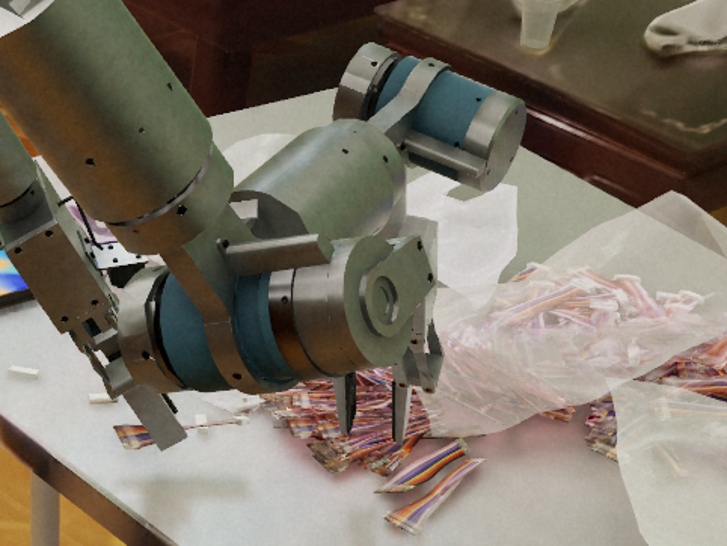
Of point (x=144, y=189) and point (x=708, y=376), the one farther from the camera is point (x=708, y=376).
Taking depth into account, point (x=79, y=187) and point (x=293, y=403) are 0.77 m apart.
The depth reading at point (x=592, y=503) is 2.00 m.
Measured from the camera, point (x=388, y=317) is 1.35 m away.
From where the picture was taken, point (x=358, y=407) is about 2.04 m away.
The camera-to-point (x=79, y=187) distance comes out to 1.29 m.
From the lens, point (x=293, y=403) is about 2.04 m away.
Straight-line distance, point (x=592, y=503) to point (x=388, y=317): 0.68 m.
